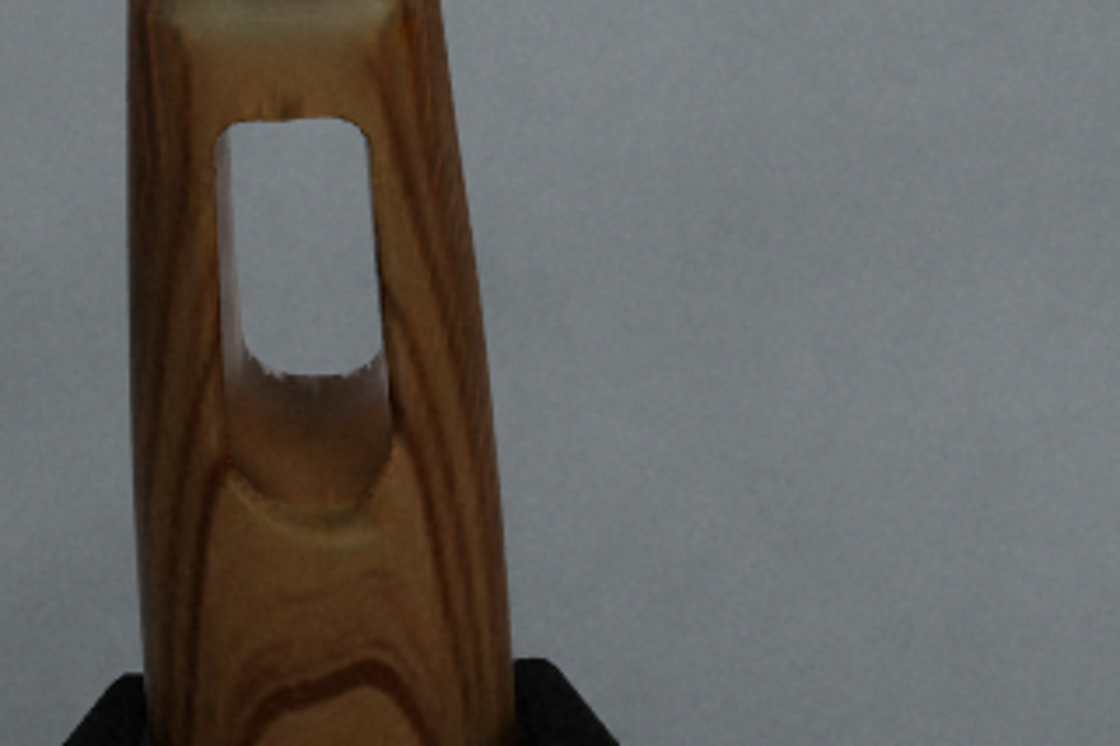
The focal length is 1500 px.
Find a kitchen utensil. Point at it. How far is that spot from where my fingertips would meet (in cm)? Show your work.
Where the fingertips would meet: at (338, 732), depth ≈ 10.7 cm
Kitchen utensil: at (393, 649), depth ≈ 8.6 cm
Ahead = object depth - fingertip depth = 8.6 - 10.7 = -2.1 cm
Right of the fingertips ≈ 0.4 cm
Down from the fingertips ≈ -1.1 cm
Total distance = √(ahead² + right² + down²) = √((-2.1)² + 0.4² + (-1.1)²) = 2.4 cm
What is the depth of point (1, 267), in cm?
20.7
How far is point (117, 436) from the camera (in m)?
0.214
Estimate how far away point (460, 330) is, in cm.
8.2
